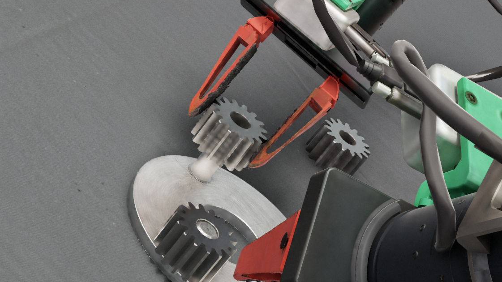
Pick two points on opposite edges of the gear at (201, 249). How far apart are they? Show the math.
Physical span ≈ 4.2 cm
Endpoints: (167, 221), (223, 266)
Apparent span = √((223 - 167)² + (266 - 221)²) = 72 px
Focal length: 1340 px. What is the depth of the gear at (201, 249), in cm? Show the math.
Distance = focal length × physical span / apparent span = 1340 × 4.2 / 72 = 78.2 cm
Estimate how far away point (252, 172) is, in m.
0.93
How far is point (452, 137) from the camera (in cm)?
52.6
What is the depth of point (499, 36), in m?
1.48
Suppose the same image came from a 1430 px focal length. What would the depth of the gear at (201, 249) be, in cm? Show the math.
Distance = focal length × physical span / apparent span = 1430 × 4.2 / 72 = 83.4 cm
